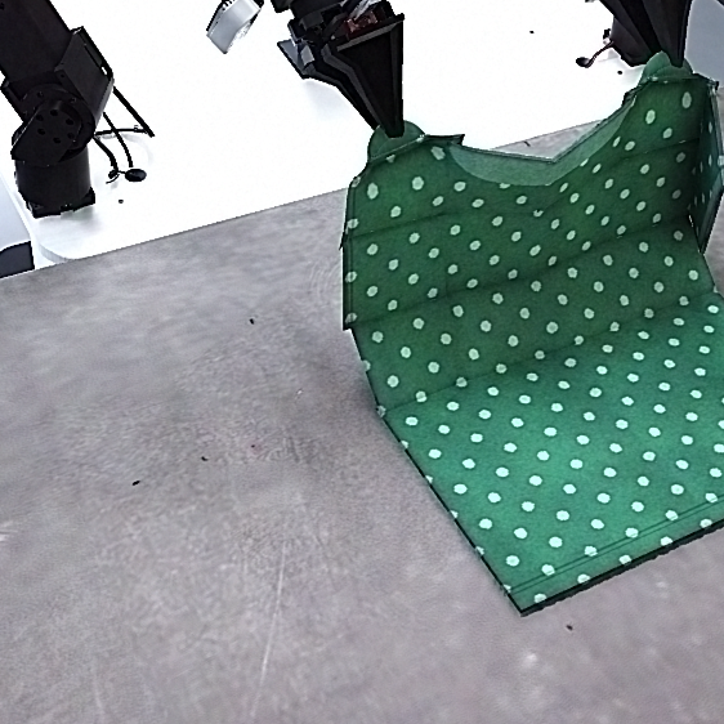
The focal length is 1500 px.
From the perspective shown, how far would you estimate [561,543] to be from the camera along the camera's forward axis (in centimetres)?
105.2

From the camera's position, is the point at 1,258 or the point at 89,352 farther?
the point at 1,258

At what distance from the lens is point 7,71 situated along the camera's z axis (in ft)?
3.860

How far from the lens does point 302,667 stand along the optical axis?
979 mm

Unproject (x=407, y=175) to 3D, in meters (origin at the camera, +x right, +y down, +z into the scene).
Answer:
(0.033, -0.135, 1.083)

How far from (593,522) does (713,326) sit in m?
0.242

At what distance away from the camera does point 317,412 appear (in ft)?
3.728

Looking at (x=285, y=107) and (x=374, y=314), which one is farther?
(x=285, y=107)

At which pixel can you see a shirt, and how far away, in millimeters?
[563,389], 1158 millimeters

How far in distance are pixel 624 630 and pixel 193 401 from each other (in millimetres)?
365

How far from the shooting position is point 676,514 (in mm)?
1074

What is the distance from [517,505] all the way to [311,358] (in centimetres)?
21.1

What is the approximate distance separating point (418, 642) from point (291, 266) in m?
0.381

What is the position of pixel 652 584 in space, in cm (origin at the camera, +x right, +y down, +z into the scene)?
(20.3, 15.6, 103.6)

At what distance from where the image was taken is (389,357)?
1140 mm

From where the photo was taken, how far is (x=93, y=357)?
116.7 cm

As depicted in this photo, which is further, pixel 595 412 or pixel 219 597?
pixel 595 412

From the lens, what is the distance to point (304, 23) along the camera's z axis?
3.392 ft
